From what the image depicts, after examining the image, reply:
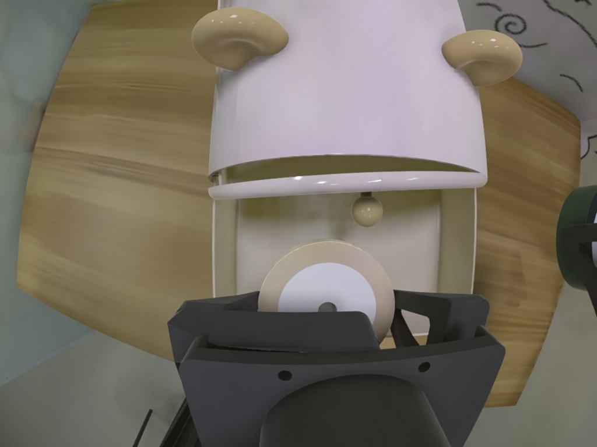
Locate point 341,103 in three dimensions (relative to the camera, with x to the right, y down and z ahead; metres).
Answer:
(0.021, -0.058, 0.137)

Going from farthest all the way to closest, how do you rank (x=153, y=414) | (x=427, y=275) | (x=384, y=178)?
(x=153, y=414) > (x=427, y=275) > (x=384, y=178)

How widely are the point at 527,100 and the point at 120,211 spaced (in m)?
0.688

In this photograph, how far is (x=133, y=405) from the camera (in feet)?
3.724

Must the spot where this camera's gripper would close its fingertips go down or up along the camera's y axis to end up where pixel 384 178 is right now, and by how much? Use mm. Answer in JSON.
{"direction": "up", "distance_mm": 69}

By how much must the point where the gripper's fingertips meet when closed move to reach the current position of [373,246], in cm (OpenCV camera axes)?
(5.8, -2.5, 10.9)

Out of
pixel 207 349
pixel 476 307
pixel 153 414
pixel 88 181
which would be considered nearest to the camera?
pixel 207 349

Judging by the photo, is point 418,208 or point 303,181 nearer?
point 303,181

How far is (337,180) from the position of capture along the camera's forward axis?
13.8 cm

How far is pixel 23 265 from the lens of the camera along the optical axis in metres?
0.378

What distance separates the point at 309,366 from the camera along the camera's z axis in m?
0.074

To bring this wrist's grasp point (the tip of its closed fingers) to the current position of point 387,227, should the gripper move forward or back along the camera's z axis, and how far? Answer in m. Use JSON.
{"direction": "forward", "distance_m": 0.109}

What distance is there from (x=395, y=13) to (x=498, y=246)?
38.9 cm

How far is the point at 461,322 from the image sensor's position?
10.3 centimetres

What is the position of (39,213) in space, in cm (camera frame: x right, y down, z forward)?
(-44.5, -1.7, 37.8)

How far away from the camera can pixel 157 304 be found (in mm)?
382

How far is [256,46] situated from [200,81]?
0.919ft

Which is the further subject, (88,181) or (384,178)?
(88,181)

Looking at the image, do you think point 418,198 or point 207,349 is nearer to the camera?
point 207,349

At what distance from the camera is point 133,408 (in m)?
1.135

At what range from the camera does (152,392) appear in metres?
1.135

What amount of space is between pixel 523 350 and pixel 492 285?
0.534 ft

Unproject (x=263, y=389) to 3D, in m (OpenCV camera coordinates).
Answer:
(-0.010, 0.047, 0.076)

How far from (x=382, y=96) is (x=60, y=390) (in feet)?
6.534

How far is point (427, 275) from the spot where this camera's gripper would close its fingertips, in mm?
159

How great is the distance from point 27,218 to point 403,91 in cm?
58.9

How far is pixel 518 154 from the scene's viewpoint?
0.386 metres
